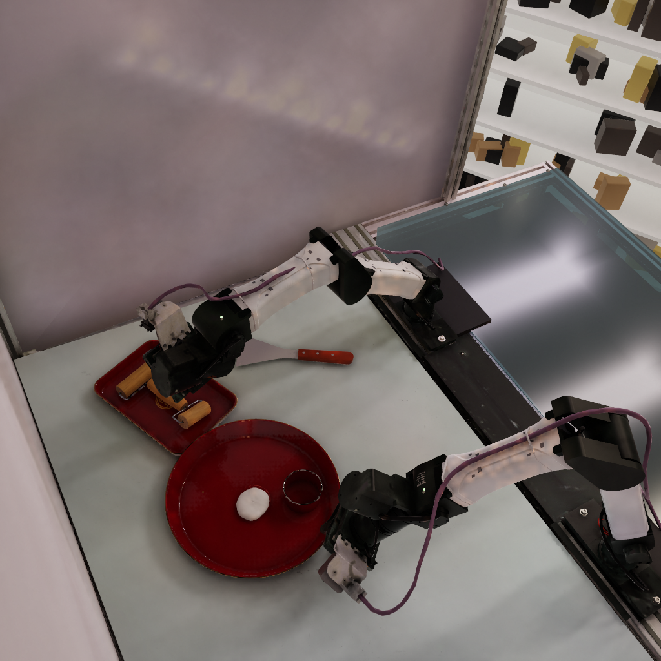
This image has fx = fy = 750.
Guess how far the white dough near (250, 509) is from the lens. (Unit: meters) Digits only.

1.28

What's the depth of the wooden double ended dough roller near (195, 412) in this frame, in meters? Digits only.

1.38

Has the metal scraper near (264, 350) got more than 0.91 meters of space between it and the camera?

yes

